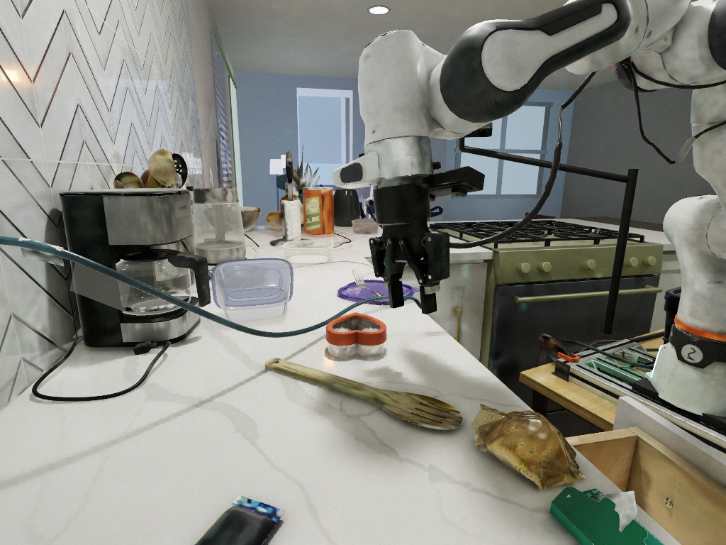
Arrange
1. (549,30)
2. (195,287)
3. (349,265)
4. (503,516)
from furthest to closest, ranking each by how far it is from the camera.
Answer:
(349,265)
(195,287)
(549,30)
(503,516)

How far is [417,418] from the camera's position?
0.470 metres

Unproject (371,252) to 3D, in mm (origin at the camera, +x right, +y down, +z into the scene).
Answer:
(13, -29, 596)

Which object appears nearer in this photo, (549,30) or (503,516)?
(503,516)

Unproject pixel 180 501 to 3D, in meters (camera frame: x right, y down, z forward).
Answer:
(-0.162, 0.202, 0.357)

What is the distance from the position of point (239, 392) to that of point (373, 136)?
0.373 metres

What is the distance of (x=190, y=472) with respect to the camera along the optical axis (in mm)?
390

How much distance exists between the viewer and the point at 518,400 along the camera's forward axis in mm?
519

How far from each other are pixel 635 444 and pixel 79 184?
1.005 metres

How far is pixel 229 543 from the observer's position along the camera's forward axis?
0.980 feet

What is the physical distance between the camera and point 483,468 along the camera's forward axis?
39.9 centimetres

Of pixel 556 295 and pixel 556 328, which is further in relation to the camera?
pixel 556 328

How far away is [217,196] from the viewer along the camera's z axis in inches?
45.13

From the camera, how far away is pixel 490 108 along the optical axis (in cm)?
43.6

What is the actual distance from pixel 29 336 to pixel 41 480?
0.840 feet

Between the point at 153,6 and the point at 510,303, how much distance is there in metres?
1.571

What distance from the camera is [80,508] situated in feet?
1.143

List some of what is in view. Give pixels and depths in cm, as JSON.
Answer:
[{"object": "heart shaped biscuit cutter", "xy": [347, 341], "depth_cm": 62.7}, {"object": "clear container", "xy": [246, 281], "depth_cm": 75.8}, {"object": "wooden spoon", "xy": [420, 412], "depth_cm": 48.3}]
